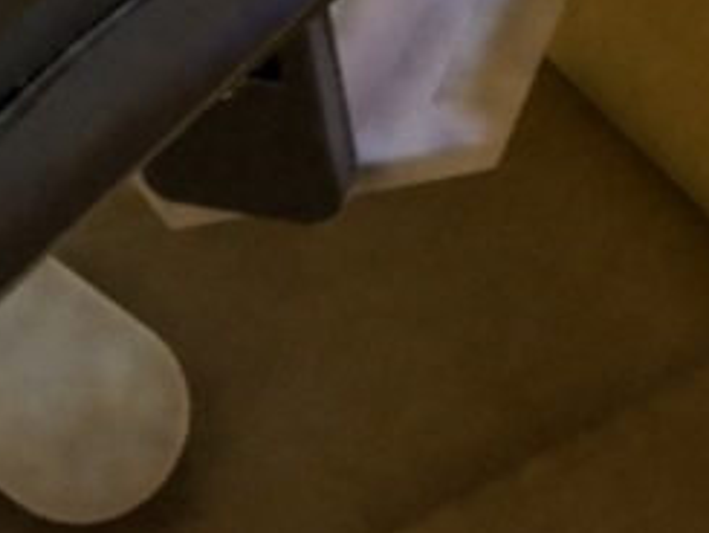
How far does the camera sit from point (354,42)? Approximately 24.1 centimeters.
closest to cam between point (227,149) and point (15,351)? Point (227,149).
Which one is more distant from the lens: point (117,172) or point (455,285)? Point (455,285).
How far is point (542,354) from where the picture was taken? Approximately 36.6 centimeters.
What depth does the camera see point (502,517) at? Approximately 34.1 centimeters.
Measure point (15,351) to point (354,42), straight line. Approximately 10.5 centimeters.
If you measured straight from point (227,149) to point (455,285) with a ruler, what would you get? Approximately 14.7 centimeters.
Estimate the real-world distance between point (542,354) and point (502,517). Approximately 3.4 centimeters.
